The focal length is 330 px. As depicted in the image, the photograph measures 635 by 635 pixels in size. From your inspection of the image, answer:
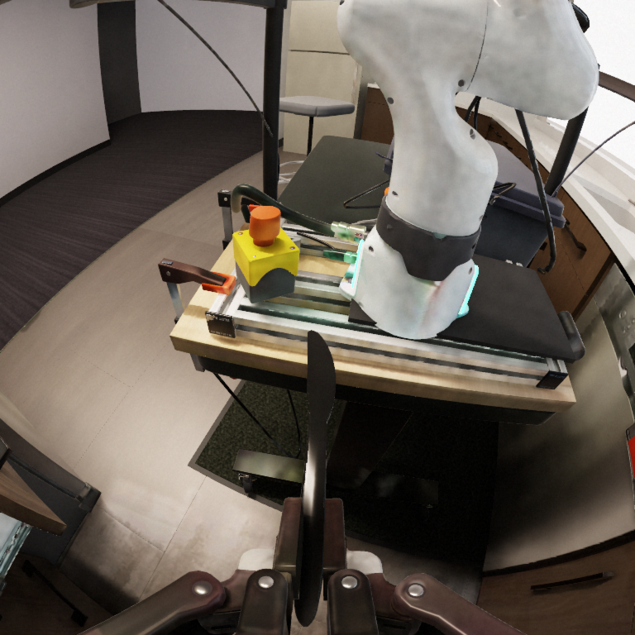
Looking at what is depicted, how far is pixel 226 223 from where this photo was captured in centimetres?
62.1

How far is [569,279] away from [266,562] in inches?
43.17

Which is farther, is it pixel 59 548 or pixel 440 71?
pixel 59 548

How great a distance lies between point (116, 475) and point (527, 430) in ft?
4.403

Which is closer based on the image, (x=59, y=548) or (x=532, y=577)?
(x=532, y=577)

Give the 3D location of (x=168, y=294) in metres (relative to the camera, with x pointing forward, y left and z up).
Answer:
(1.515, 0.748, 0.114)

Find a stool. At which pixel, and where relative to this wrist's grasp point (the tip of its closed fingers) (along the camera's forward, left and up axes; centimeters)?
(332, 108), offset (151.5, -9.2, 129.8)

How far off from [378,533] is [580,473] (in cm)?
61.1

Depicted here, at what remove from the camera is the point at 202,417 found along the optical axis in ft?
3.556

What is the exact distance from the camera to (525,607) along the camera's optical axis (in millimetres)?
415

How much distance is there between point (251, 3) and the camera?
0.316 metres

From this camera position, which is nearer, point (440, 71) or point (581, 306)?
point (440, 71)

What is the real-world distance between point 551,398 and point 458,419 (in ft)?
2.742

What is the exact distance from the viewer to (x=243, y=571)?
0.078 meters

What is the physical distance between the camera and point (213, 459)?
3.191 ft

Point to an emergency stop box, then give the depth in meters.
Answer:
(257, 253), 0.359 meters

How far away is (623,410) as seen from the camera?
0.430 metres

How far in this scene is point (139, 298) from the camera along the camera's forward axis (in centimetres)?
148.3

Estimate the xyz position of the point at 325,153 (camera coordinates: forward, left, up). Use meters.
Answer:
(1.075, -0.028, 0.592)
